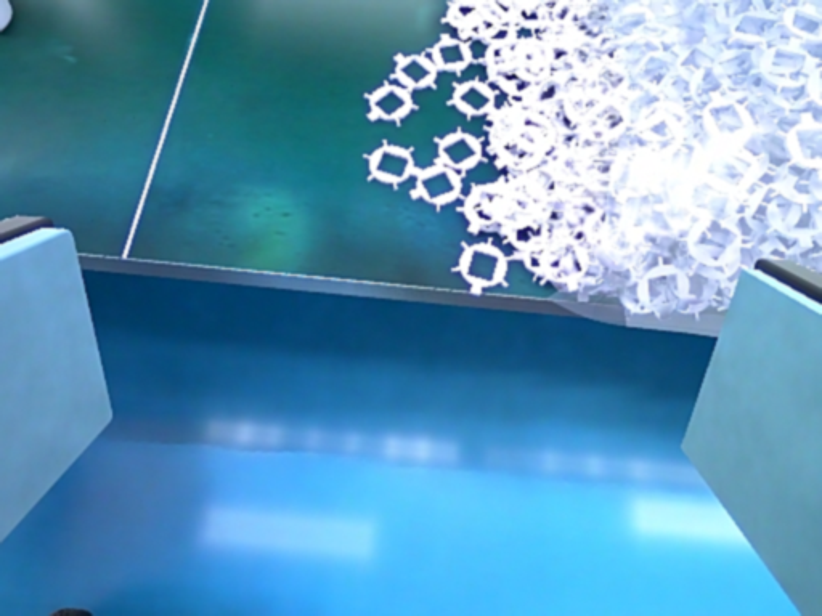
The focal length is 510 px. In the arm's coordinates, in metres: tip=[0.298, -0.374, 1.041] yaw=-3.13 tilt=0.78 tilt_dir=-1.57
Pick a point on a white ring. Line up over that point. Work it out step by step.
White ring: pixel (397, 153)
Spot straight below the gripper: (390, 488)
Error right in the image ≈ -0.011 m
Error up in the image ≈ 0.261 m
Image right, in the arm's axes = (cos(yaw), sin(yaw)) = (cos(-3.13), sin(-3.13)) = (-1.000, -0.012)
Image up, in the arm's axes = (-sin(yaw), cos(yaw)) = (0.012, -1.000)
Move = error right * image right + error up * image up = -0.011 * (-1.000, -0.012) + 0.261 * (0.012, -1.000) = (0.014, -0.261) m
Goal = tip + move = (0.298, -0.374) + (0.014, -0.261) = (0.312, -0.635) m
Distance to move = sqrt(0.014^2 + (-0.261)^2) = 0.261 m
Lined up before moving (within 0.02 m)? 0.261 >= 0.02, so no
